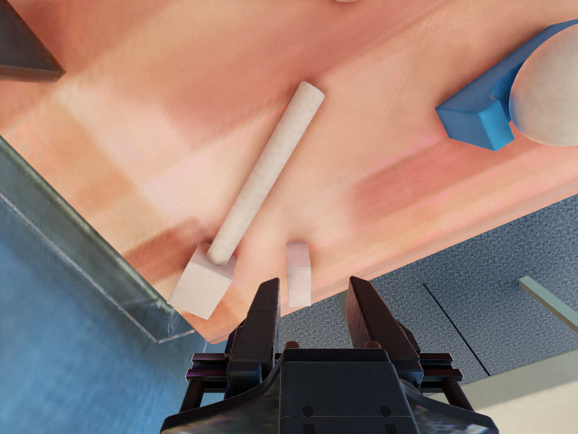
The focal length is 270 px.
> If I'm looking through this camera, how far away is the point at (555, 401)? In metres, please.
about 0.204 metres
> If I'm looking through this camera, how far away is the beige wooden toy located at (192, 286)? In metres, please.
about 0.152 metres
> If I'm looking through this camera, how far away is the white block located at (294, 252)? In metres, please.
about 0.162 metres
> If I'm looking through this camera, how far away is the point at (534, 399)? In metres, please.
about 0.202 metres
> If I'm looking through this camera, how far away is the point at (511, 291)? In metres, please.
about 0.884 metres
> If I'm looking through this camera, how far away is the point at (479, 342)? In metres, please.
about 0.985 metres
